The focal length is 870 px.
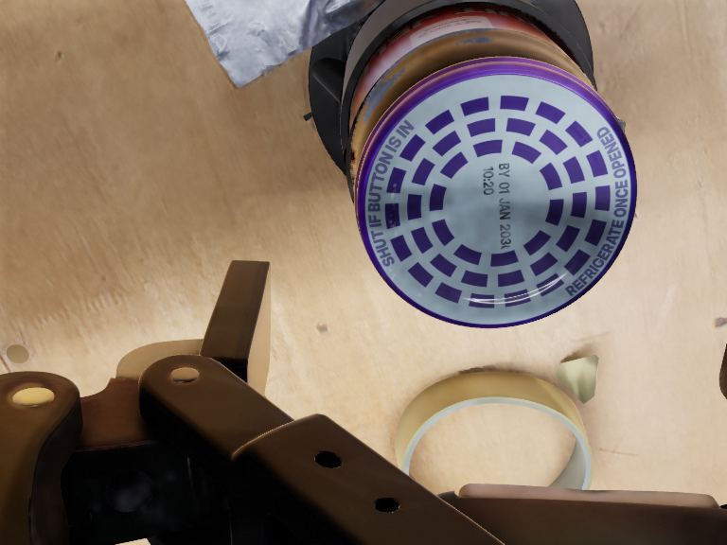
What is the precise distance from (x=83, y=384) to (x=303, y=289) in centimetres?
10.9

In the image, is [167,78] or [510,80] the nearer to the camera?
[510,80]

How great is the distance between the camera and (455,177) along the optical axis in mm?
203

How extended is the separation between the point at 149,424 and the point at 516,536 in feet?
0.16

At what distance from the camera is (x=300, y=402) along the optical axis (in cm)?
38.7

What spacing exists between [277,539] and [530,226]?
5.09 inches

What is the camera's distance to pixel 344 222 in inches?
13.81

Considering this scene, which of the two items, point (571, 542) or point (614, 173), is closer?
point (571, 542)

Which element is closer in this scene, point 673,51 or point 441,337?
point 673,51

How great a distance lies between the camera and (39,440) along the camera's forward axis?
0.317 feet

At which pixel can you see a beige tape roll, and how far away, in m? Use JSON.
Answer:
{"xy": [408, 430], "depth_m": 0.372}

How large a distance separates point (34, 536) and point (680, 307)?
325mm

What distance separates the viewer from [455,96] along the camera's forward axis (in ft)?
0.63

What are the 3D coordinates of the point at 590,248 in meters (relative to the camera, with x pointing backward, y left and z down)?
(-0.208, -0.054, -0.006)

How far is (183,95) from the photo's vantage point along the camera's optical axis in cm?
32.9

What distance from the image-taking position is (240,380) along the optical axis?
0.11m

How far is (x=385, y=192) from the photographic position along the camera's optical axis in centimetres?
20.2

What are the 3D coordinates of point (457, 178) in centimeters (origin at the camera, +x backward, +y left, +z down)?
(-20.3, -2.2, -2.2)
